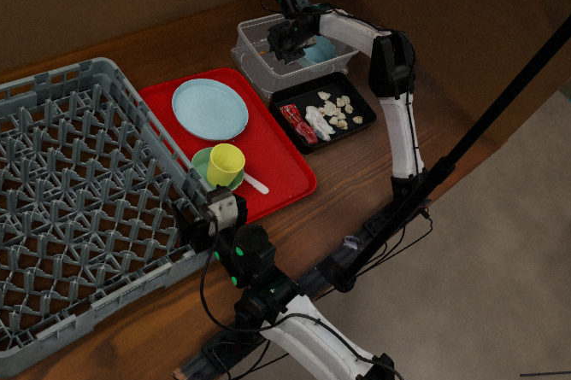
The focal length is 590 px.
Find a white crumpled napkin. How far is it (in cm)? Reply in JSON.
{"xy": [322, 131], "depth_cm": 156.1}
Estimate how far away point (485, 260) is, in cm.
266.5
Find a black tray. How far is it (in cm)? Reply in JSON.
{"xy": [336, 84], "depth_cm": 168.9}
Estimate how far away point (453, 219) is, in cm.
270.5
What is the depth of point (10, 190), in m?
1.068
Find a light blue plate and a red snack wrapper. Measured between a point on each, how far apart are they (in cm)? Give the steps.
Light blue plate: pixel (198, 99), depth ≈ 145.7 cm
Red snack wrapper: pixel (309, 132), depth ≈ 153.3 cm
Difference across the image ≈ 27.6 cm
Depth difference = 153.3 − 145.7 = 7.6 cm
Straight-line distance = √(difference across the image² + depth difference²) = √(27.6² + 7.6²) = 28.6 cm
